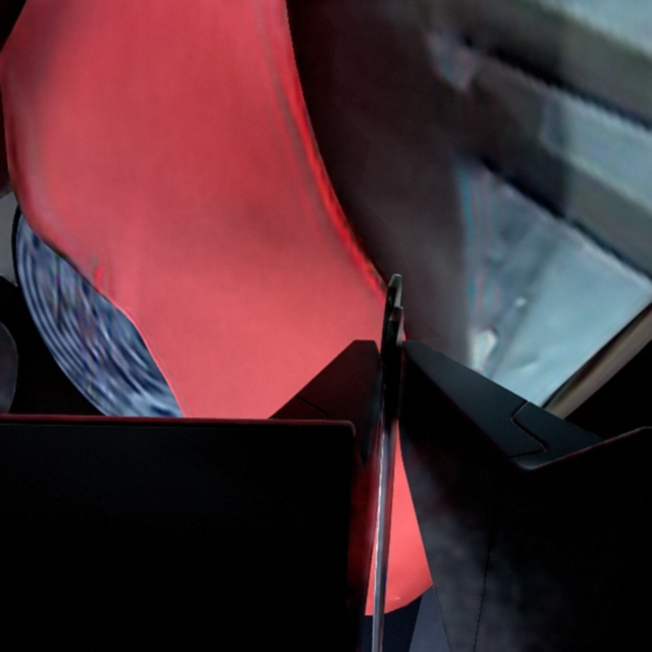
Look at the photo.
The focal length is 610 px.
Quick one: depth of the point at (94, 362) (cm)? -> 20.0 cm.
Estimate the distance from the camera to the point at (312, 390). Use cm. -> 8.0 cm.
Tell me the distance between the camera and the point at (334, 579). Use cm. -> 4.2 cm.
